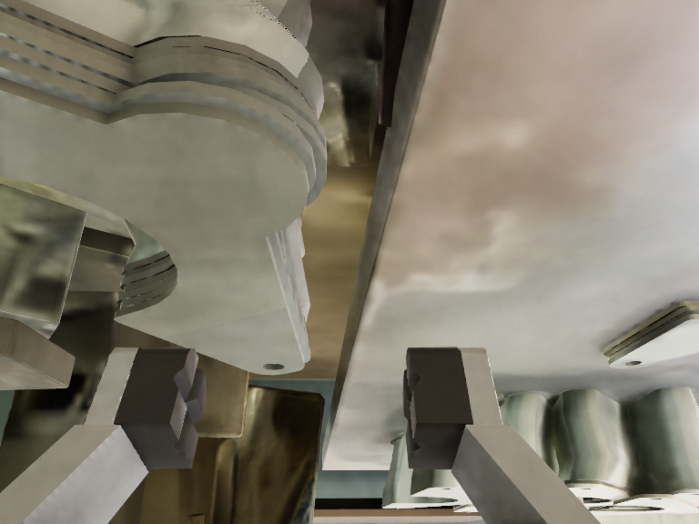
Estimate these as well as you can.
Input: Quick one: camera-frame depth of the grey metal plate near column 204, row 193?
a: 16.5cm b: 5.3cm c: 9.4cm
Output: c
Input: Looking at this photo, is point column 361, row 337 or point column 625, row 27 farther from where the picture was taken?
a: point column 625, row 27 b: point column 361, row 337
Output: b
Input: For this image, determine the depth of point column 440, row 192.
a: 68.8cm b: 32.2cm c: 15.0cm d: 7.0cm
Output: c
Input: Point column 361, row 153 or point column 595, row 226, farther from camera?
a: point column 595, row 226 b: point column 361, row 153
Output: b
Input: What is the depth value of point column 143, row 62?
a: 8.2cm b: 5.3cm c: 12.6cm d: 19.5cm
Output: a
